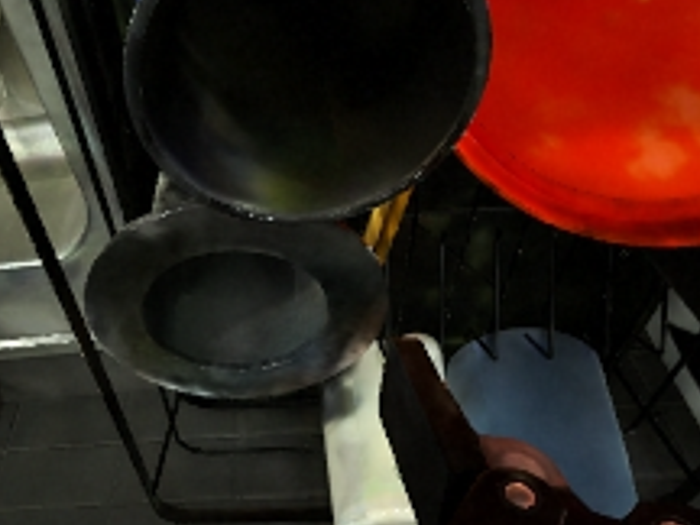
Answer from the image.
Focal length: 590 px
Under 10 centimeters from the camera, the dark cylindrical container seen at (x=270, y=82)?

No

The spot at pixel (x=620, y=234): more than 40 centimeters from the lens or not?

No

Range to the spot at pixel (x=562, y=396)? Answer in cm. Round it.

34 centimeters

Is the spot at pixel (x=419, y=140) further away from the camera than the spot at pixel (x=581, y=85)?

No

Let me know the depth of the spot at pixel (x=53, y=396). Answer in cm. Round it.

46 centimeters

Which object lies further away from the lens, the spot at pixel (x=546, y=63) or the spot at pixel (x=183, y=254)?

The spot at pixel (x=546, y=63)

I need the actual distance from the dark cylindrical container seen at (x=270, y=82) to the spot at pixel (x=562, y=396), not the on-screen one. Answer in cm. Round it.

25 centimeters

